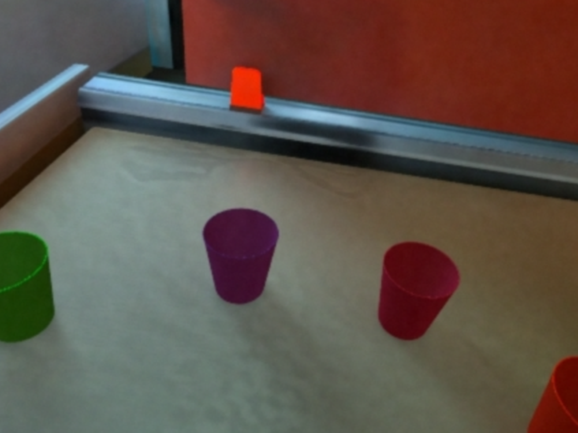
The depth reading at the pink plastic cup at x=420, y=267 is 50 centimetres.
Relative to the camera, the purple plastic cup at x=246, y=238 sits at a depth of 53 centimetres.
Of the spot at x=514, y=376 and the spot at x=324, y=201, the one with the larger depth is the spot at x=324, y=201.
